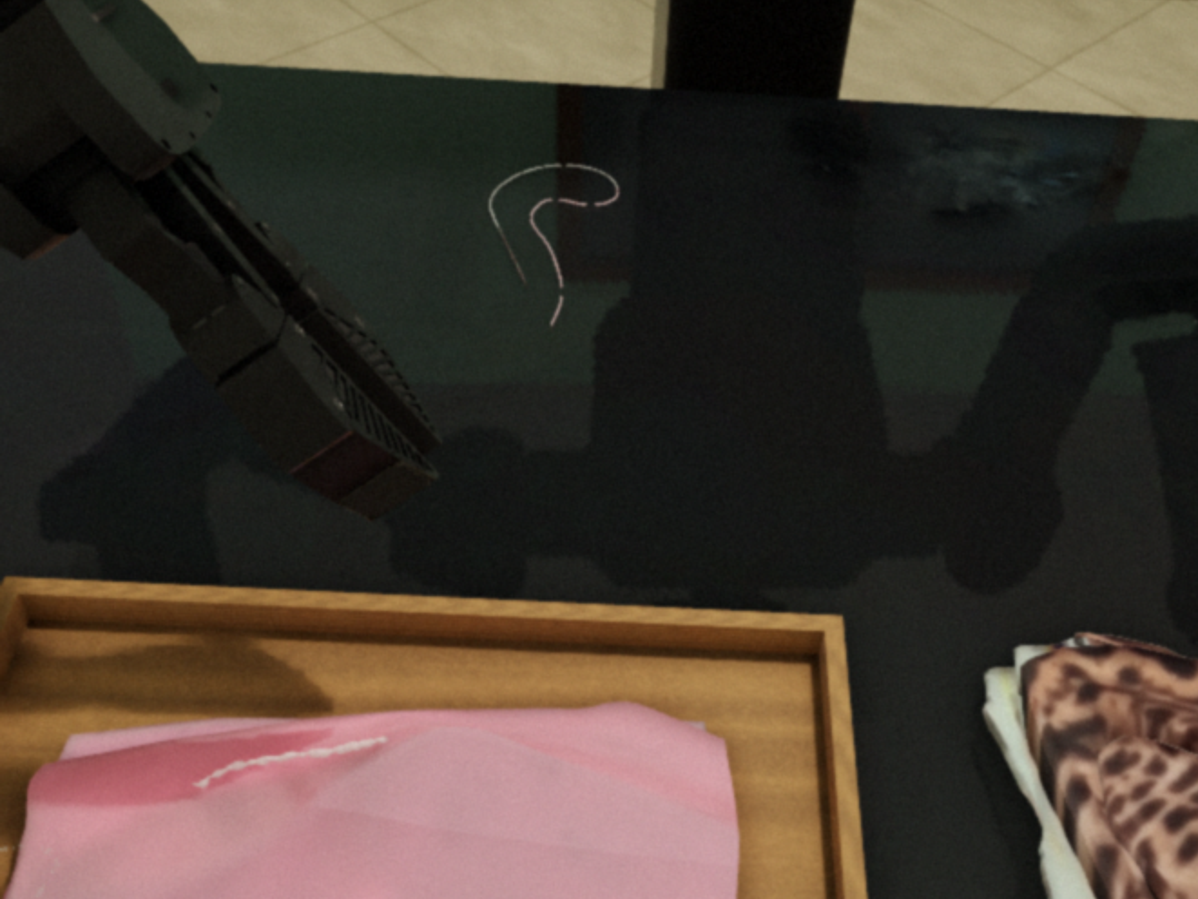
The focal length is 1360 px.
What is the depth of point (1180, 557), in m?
0.629
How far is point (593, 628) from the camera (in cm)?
55.5
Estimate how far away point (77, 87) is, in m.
0.364
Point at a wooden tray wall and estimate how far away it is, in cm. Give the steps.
Position in the image: (414, 611)
Endpoints: (20, 597), (822, 635)
Size in the image = sqrt((822 - 20)^2 + (635 - 597)^2) = 803 px
True size: about 32.4 cm
Distance from the camera = focal length * true size / size in the image = 1360 * 32.4 / 803 = 54.9 cm
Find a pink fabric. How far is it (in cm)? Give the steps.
Position in the image: (178, 874)
Endpoints: (13, 873), (737, 873)
Size in the image = 737 - 13 = 724 px
True size: about 24.6 cm
Distance from the camera = focal length * true size / size in the image = 1360 * 24.6 / 724 = 46.2 cm
